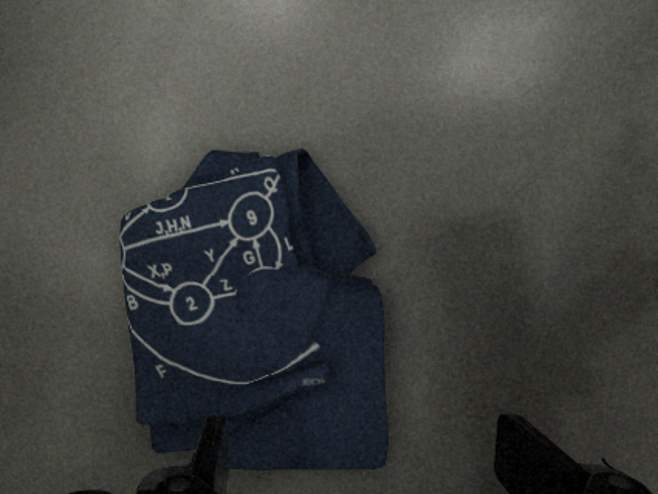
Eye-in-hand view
Pixel column 209, row 471 appears at a camera distance of 0.11 m.
Pixel column 356, row 383 appears at a camera distance of 0.33 m.
Pixel column 313, row 418 appears at a camera distance of 0.33 m.
